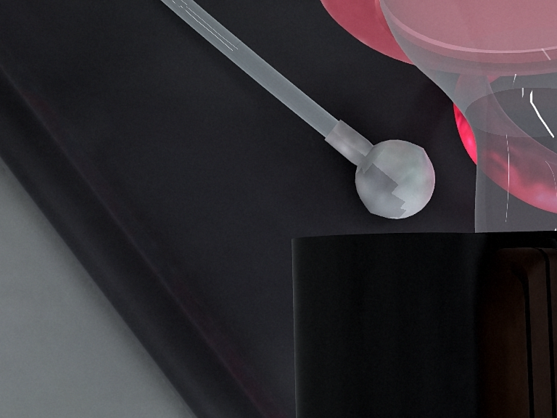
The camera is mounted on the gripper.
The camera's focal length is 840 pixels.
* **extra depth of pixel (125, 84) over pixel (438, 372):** 13.6 centimetres
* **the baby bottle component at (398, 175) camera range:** 18.1 centimetres
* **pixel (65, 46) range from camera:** 18.0 centimetres
